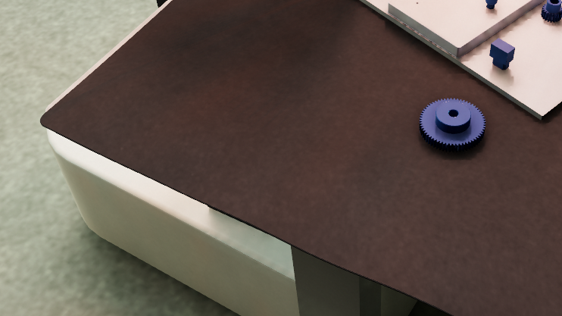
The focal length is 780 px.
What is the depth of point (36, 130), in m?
1.942
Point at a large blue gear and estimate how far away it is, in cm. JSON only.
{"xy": [452, 134], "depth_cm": 73.1}
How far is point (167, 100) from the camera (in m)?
0.781
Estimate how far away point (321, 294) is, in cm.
84.5
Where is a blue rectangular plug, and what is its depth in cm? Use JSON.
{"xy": [507, 52], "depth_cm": 77.2}
